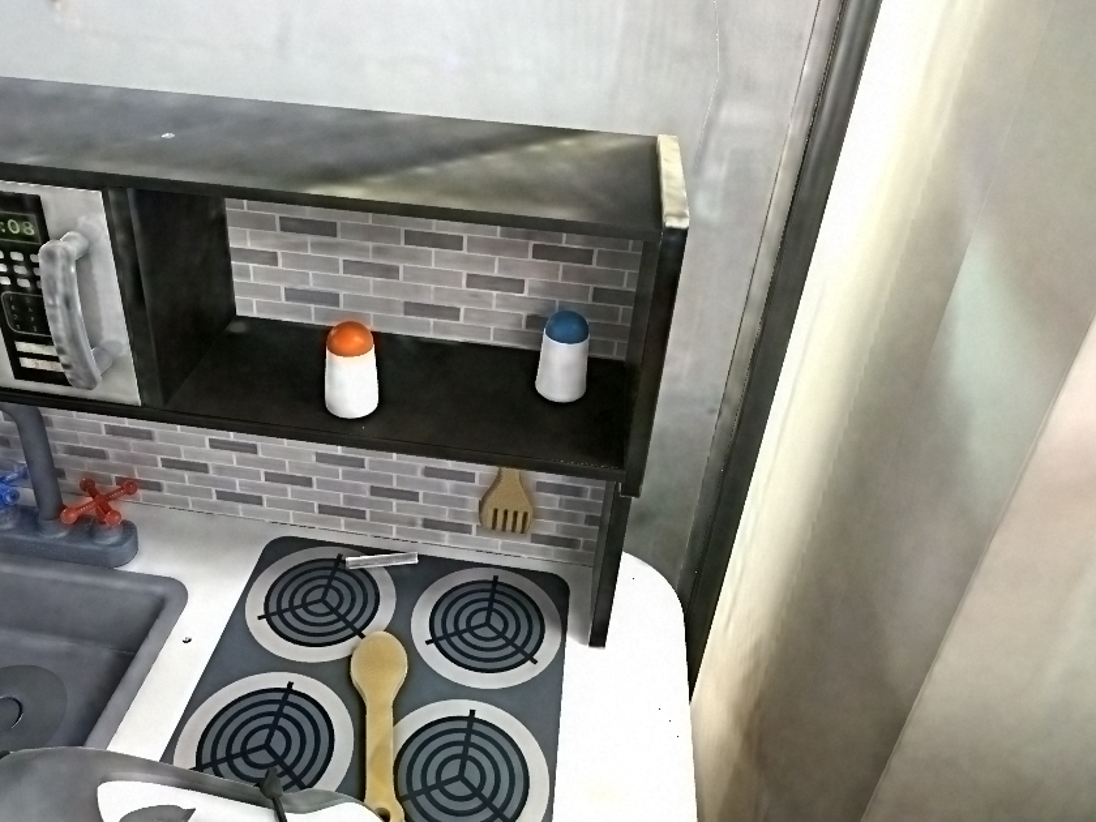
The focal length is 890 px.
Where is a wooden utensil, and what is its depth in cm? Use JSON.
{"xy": [369, 669], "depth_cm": 64.4}
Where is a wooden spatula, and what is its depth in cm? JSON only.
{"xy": [497, 504], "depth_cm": 72.3}
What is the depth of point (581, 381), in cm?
59.4
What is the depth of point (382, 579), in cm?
72.9
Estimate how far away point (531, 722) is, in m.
0.624
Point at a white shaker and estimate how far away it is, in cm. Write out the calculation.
Location: (564, 351)
Endpoints: (559, 401), (566, 310)
Span in the image = sqrt((566 - 559)**2 + (401 - 310)**2) = 91 px
Physical span ~ 6.2 cm
Distance = focal length * physical span / span in the image = 890 * 6.2 / 91 = 60.6 cm
